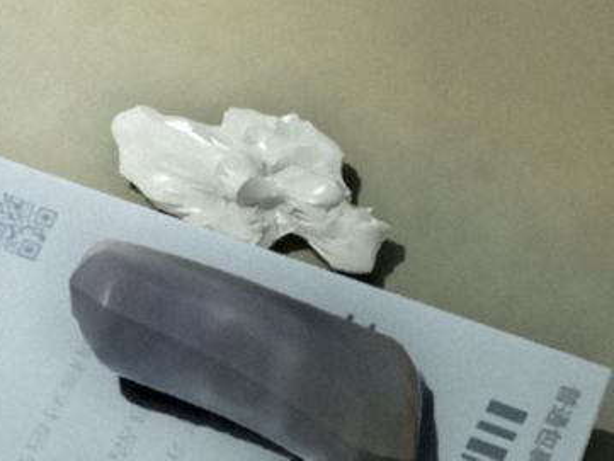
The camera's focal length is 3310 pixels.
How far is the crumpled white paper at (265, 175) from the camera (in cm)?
64.0
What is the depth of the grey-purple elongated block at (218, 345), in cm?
57.1
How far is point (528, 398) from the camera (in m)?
0.585
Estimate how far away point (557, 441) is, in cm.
58.1
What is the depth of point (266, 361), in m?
0.564
